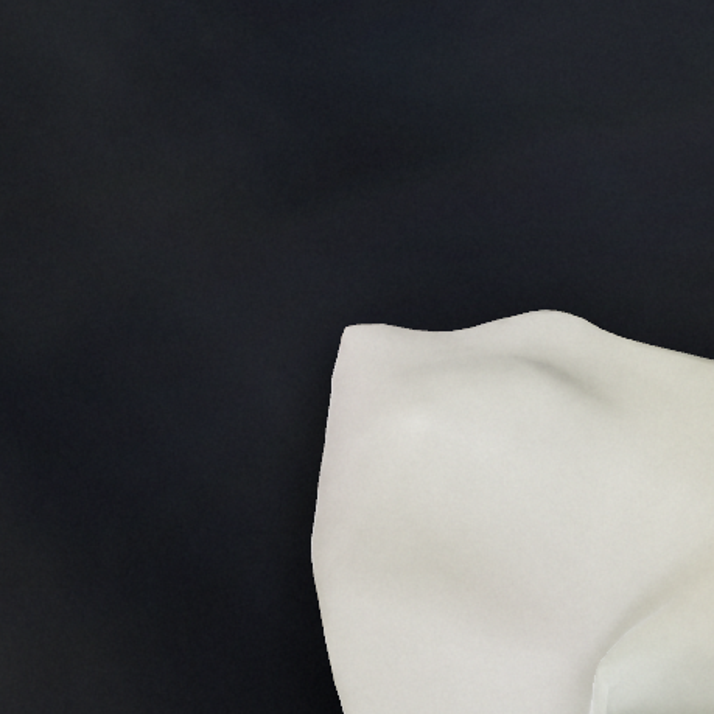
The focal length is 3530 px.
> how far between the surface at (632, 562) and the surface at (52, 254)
6.1 centimeters
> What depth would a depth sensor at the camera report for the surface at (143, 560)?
33.4 centimeters
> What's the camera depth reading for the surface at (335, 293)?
34.3 centimeters
